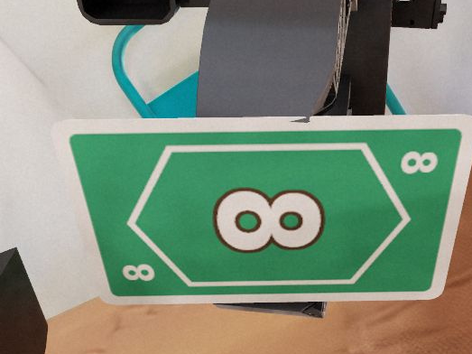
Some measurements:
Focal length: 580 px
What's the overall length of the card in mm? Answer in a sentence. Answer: It measures roughly 84 millimeters.
